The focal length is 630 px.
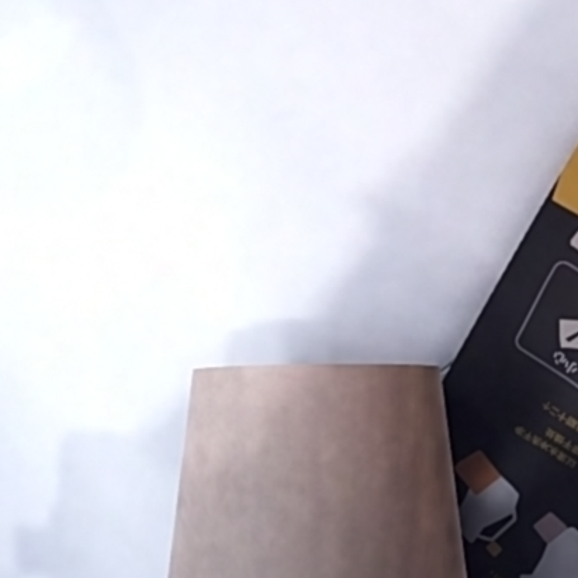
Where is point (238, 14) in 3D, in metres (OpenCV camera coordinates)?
(-0.014, -0.079, 0.175)

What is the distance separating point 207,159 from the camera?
7.05 inches

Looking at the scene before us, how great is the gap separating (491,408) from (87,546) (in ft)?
0.400

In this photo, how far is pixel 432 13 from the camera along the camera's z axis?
0.514 ft

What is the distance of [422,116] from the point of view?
158 mm

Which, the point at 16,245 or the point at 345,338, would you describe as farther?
the point at 16,245

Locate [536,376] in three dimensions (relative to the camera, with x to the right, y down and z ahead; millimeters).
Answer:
(58, 20, 146)

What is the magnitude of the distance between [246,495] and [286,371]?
2.1cm

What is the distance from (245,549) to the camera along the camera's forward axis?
0.363 feet

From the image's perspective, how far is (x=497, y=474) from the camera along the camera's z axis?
5.91 inches

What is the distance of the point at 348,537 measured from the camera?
10.8 centimetres

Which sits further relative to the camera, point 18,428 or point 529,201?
point 18,428

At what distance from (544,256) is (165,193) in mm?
105

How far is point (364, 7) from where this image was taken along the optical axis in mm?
163

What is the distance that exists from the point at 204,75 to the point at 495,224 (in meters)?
0.092

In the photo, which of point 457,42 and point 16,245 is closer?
point 457,42

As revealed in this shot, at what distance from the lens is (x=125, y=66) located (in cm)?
18.8

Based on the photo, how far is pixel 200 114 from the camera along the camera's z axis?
180 mm

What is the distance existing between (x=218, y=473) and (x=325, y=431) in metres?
0.021

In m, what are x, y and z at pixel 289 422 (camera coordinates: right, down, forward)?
(0.000, 0.023, 0.113)

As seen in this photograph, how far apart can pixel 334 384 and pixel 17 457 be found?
5.08 inches
